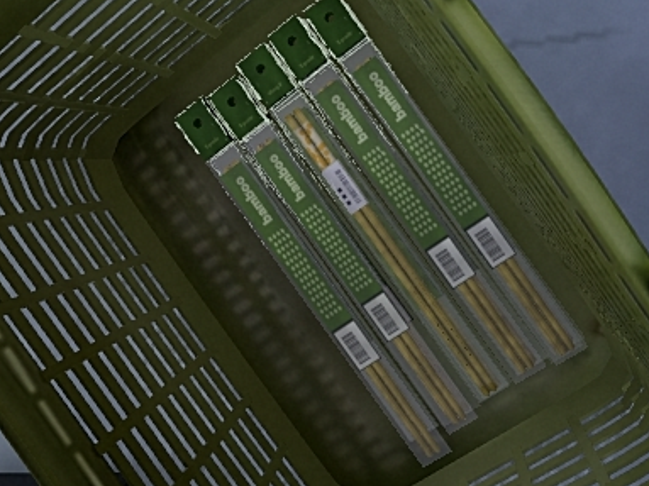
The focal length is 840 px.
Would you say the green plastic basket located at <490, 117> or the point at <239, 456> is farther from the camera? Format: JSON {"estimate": "point at <239, 456>"}
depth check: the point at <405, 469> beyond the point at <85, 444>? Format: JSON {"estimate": true}
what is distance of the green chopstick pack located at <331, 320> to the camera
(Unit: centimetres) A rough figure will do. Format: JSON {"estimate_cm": 59}
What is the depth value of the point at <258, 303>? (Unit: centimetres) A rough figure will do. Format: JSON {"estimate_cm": 62}
